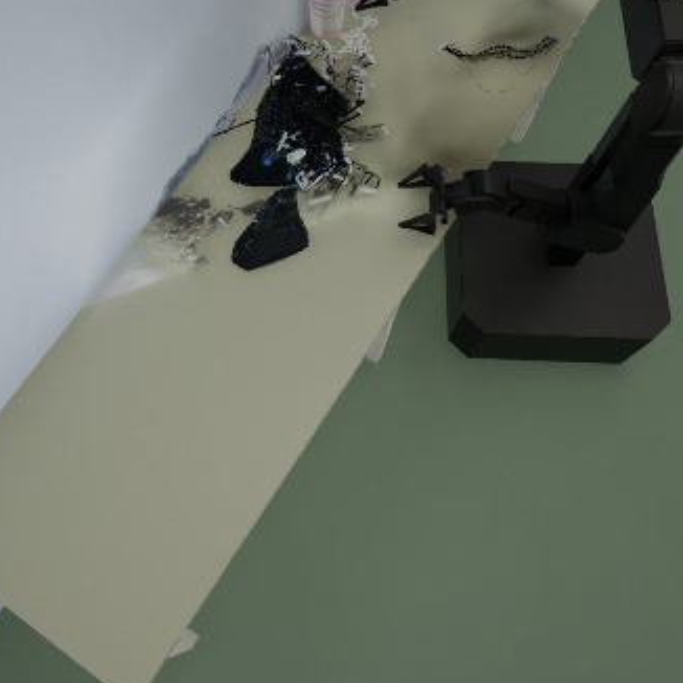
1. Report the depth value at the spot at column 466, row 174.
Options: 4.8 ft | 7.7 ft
4.8 ft
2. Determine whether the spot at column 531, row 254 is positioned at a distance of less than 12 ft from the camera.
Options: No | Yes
Yes
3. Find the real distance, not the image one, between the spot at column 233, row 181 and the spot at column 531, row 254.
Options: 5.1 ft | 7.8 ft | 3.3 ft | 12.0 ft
3.3 ft
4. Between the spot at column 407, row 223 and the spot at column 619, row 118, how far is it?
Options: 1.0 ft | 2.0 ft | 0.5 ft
2.0 ft
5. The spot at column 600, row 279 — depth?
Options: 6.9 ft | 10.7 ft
6.9 ft
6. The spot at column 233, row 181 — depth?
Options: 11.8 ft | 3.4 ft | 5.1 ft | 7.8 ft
5.1 ft
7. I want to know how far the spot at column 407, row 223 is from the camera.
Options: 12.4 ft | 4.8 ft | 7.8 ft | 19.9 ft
4.8 ft
